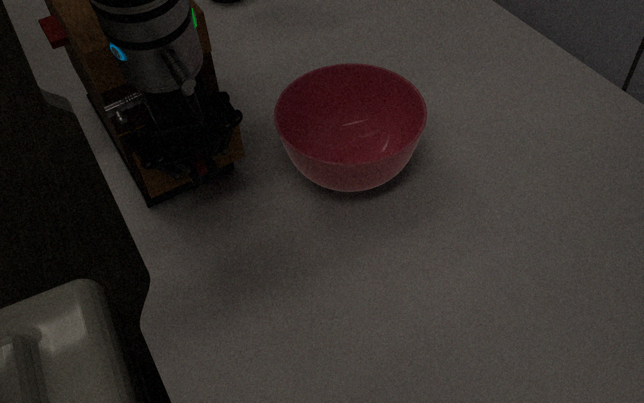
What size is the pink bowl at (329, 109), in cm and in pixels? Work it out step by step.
Real span ≈ 14.9 cm
Opposite edges: (289, 156), (419, 91)
Span in pixels = √((419 - 289)² + (156 - 91)²) = 145 px
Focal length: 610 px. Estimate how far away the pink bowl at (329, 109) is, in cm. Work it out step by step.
Depth = focal length · real span / span in pixels = 610 · 14.9 / 145 = 62.7 cm
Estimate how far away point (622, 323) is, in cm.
52.3
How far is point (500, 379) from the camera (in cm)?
49.6
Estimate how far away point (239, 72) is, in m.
0.774
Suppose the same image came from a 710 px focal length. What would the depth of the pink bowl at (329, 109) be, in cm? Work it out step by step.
Depth = focal length · real span / span in pixels = 710 · 14.9 / 145 = 73.0 cm
